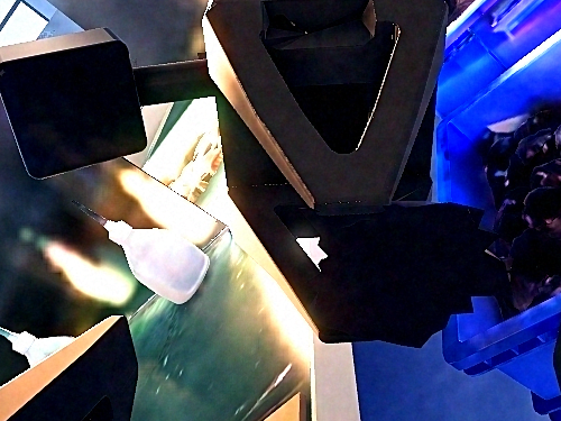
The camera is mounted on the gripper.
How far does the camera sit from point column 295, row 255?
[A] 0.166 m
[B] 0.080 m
A
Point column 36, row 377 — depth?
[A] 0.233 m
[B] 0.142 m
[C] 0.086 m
C
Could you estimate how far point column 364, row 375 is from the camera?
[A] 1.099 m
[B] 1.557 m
B
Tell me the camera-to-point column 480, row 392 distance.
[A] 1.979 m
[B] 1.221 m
B
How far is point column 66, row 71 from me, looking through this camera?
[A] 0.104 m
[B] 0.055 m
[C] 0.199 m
C
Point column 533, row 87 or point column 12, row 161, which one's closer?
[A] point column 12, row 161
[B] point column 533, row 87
A
